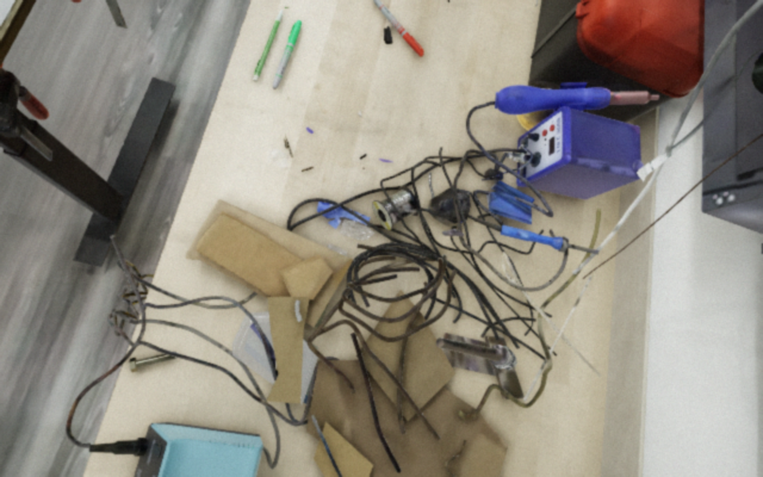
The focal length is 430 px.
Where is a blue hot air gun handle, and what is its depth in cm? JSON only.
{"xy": [521, 100], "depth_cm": 72.3}
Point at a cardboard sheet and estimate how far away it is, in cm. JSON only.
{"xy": [291, 342], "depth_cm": 58.7}
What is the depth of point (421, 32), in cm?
80.0
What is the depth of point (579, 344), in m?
0.759
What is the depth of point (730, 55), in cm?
52.9
